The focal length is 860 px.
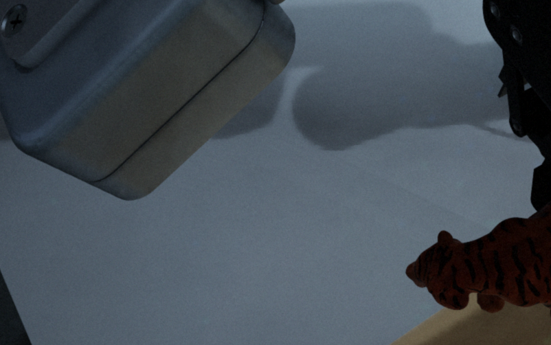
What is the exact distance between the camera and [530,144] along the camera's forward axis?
46.8cm

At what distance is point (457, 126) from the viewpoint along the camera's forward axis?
0.489 meters

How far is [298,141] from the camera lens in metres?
0.513

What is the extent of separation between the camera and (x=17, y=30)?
134mm

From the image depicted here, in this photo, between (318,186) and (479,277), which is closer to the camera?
(479,277)

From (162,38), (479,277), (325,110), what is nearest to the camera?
(162,38)

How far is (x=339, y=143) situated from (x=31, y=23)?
0.379 metres

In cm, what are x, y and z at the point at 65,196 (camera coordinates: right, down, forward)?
(-12.8, 1.5, 53.3)

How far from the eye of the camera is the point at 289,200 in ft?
1.599

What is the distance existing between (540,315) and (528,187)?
144mm

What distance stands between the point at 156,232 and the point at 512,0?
31.0 centimetres

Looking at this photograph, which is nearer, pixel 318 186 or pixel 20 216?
pixel 318 186

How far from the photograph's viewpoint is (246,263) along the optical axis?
46.9 cm

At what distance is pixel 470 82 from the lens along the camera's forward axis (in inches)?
19.94

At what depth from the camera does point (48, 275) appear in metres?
0.498

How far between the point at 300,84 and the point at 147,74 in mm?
419

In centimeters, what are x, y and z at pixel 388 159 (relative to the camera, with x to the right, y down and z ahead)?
(6.4, -0.7, 48.7)
